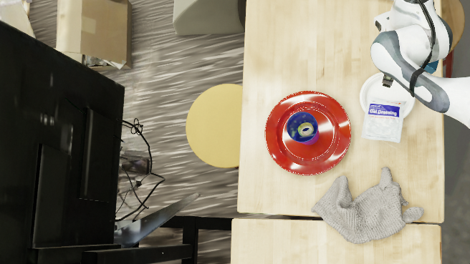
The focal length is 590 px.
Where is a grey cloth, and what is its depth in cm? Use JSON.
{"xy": [385, 197], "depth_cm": 168.5}
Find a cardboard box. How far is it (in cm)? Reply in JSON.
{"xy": [84, 23], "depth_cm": 290.3}
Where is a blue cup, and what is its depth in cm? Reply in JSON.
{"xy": [291, 123], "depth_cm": 171.4}
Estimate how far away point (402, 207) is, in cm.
169.3
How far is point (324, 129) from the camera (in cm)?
179.6
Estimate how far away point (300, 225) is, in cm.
176.8
